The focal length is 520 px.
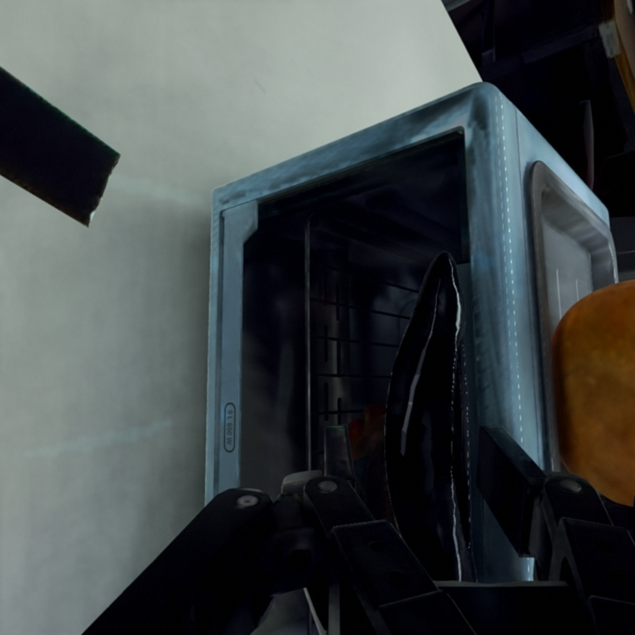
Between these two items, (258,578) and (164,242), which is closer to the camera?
(258,578)

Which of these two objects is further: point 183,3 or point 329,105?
point 329,105

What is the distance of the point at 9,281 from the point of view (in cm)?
24.7

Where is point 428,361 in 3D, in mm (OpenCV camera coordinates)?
(37, 15, 175)

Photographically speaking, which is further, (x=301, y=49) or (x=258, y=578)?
(x=301, y=49)

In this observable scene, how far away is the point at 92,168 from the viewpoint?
0.284 m

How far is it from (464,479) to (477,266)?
77mm

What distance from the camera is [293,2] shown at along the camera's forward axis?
0.437m

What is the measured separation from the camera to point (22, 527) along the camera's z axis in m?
0.240

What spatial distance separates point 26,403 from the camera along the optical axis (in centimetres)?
24.7

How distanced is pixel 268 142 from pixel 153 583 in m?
0.355

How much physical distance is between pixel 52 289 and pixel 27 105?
9.3 centimetres

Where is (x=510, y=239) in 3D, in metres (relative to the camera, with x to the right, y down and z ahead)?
(0.071, -0.028, 0.191)

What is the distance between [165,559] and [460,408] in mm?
118

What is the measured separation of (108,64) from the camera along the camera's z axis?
0.298m

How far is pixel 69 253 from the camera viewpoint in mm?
270

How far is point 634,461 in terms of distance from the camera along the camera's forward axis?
7.01 inches

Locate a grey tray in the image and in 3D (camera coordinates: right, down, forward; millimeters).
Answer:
[574,233], at (138, -45, 281)
